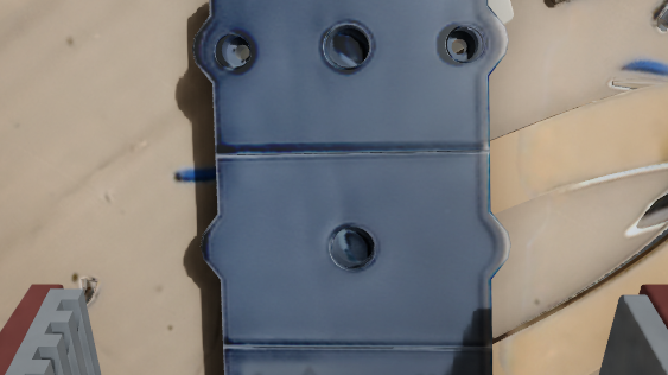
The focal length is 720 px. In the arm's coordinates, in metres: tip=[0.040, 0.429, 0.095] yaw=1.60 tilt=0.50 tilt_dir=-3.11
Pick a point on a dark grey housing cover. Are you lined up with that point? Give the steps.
Dark grey housing cover: at (362, 367)
Spot straight below the gripper: (344, 301)
Error right in the picture ~ 0.003 m
Error up in the picture ~ -0.011 m
Picture right, in the arm's axes = (cos(yaw), sin(yaw)) = (cos(1.60), sin(1.60)) = (-0.029, 1.000)
Picture up, in the arm's axes = (-sin(yaw), cos(yaw)) = (-1.000, -0.029)
Move = error right * picture right + error up * picture up = 0.003 * (-0.029, 1.000) + (-0.011) * (-1.000, -0.029) = (0.011, 0.003) m
New position = tip + move = (0.040, 0.429) + (0.011, 0.003) = (0.051, 0.432) m
Distance to move = sqrt(0.011**2 + 0.003**2) = 0.011 m
Lined up (within 0.02 m)? 0.011 < 0.02, so yes
